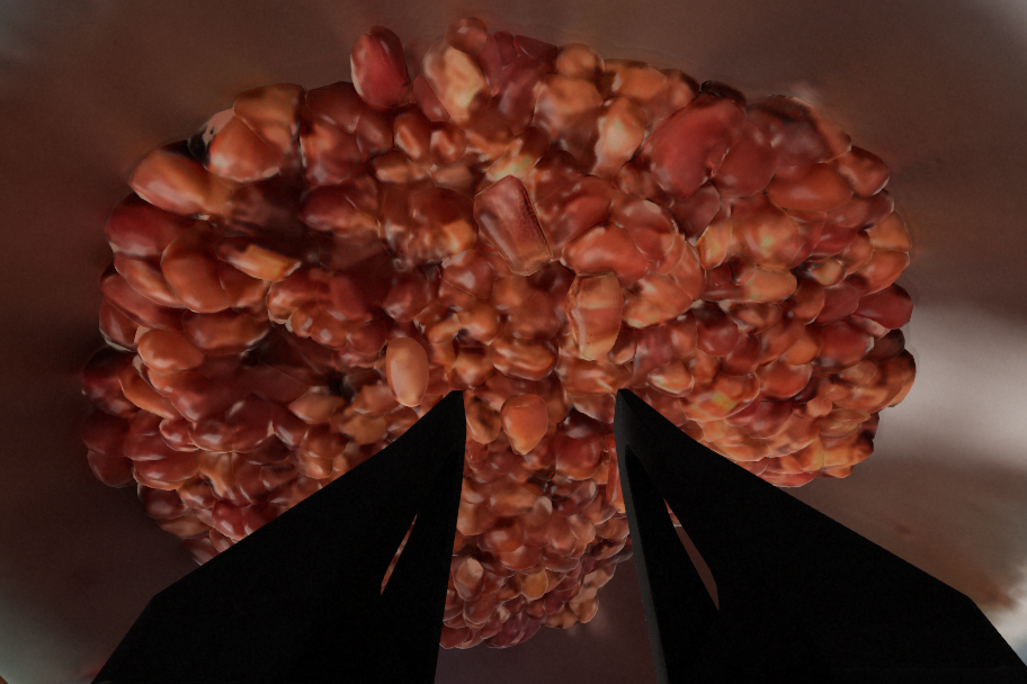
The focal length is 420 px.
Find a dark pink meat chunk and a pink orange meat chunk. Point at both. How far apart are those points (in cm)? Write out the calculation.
Dark pink meat chunk: at (502, 209), depth ~ 15.0 cm
Pink orange meat chunk: at (601, 306), depth ~ 16.7 cm
Difference in the image plane ~ 5.0 cm
Depth difference = 16.7 - 15.0 = 1.7 cm
Straight-line distance = sqrt(difference in the image plane**2 + depth difference**2) = sqrt(5.0**2 + 1.7**2) = 5.3 cm
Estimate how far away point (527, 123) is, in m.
0.164
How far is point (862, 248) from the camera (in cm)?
16.0
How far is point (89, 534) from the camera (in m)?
0.202
